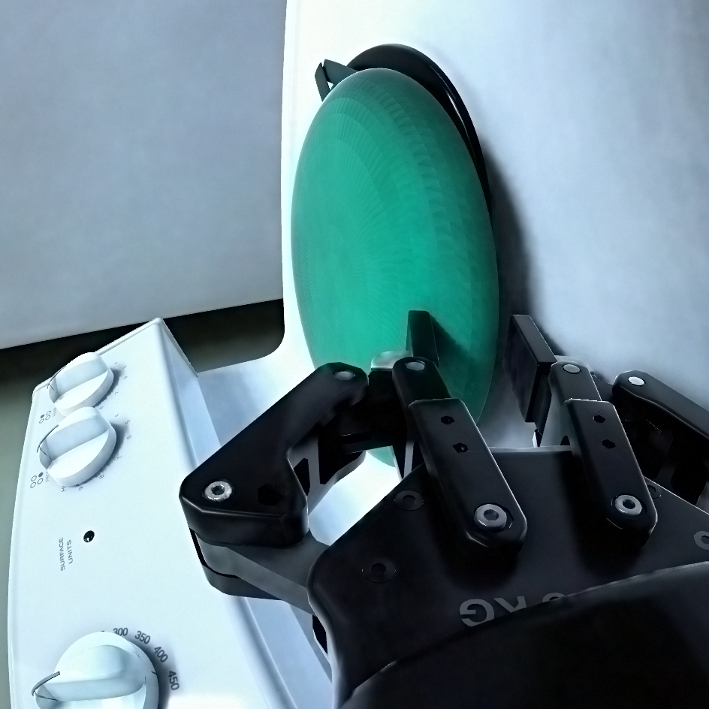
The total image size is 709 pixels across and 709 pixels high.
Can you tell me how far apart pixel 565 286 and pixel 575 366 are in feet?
0.12

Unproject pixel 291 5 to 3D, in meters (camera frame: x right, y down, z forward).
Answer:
(-0.054, -0.261, 0.295)

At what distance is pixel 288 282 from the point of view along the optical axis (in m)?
0.40

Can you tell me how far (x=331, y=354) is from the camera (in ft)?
0.85

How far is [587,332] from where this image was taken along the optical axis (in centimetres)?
14.1

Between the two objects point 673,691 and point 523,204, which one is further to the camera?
point 523,204

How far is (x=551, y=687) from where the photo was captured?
1.29 inches

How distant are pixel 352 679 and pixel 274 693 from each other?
0.11 meters

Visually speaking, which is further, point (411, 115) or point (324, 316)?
point (324, 316)

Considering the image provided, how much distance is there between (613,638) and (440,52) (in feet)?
0.68

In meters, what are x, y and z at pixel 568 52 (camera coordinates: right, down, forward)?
(0.065, -0.093, 0.117)

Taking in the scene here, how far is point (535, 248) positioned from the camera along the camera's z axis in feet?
0.51

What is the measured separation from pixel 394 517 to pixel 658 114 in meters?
0.12

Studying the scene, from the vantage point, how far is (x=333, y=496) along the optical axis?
29.5cm

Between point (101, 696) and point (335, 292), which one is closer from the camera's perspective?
point (101, 696)

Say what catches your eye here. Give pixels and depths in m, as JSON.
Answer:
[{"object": "stove knob", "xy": [119, 701], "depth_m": 0.129}]

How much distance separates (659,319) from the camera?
11.5 centimetres

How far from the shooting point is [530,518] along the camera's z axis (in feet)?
0.26
